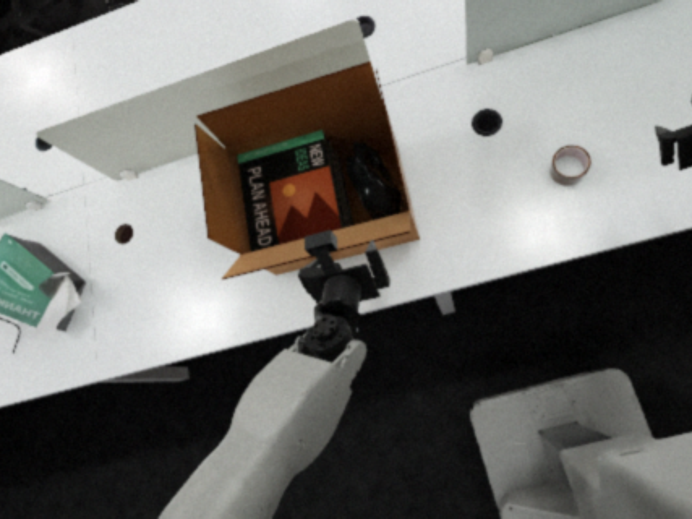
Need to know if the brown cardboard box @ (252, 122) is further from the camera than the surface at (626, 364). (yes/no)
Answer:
No
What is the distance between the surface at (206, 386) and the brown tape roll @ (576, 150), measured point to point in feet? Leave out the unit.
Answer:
5.5
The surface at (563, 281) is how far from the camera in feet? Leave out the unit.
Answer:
6.1
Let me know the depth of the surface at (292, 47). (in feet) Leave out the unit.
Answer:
3.8
